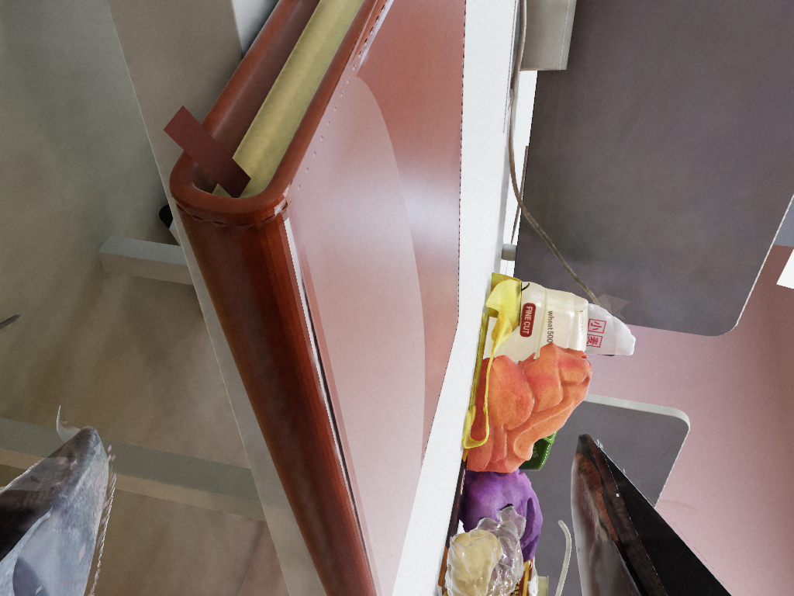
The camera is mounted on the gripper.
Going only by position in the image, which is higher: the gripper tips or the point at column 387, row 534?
The gripper tips.

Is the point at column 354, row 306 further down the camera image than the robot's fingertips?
No.

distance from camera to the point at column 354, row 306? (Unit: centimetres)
15.3

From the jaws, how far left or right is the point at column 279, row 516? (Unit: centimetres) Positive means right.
-3.5

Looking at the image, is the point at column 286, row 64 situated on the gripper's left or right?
left

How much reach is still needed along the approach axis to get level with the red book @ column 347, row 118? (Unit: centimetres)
4.3

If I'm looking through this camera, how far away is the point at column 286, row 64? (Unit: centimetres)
13.6

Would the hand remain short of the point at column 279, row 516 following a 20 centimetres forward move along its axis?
No.

